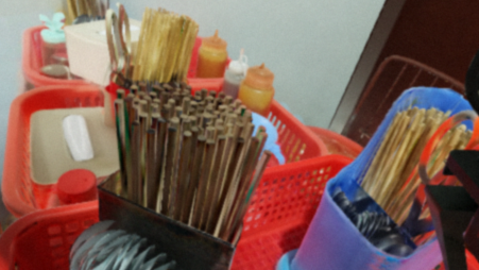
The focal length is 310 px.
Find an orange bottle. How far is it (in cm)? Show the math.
Location: (215, 69)
Edge pixels: (196, 61), (226, 65)
Apparent size = sqrt((226 - 196)**2 + (65 - 61)**2) = 30 px
True size ~ 6.8 cm
Distance = focal length * true size / apparent size = 310 * 6.8 / 30 = 70.3 cm
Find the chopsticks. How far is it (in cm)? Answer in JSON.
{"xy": [176, 52], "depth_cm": 50.8}
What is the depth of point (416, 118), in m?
0.312
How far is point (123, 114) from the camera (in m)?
0.211
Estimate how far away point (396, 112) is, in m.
0.328
